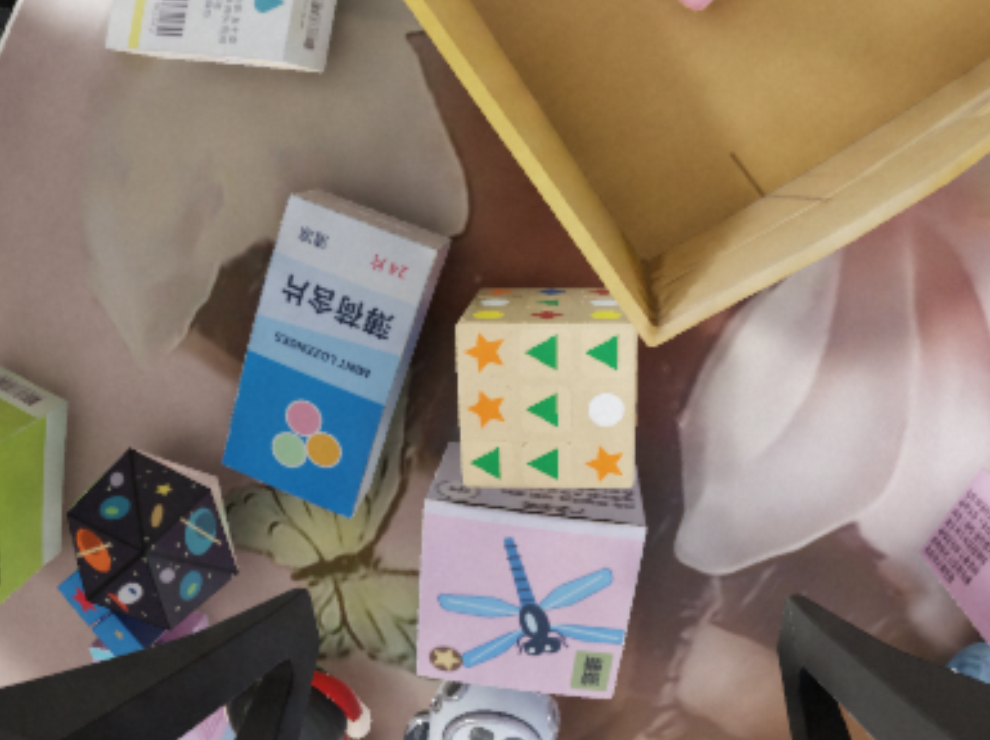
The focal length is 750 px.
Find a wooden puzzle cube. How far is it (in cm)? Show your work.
Pixel: (536, 371)
Edge pixels: (458, 387), (634, 387)
Apparent size = 634 - 458 = 176 px
True size ≈ 4.8 cm
Distance from the camera = focal length × true size / apparent size = 750 × 4.8 / 176 = 20.5 cm
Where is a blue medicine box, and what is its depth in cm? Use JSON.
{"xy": [322, 409], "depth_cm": 23.1}
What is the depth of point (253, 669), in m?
0.10
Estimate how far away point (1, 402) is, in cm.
23.2
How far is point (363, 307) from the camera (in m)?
0.22
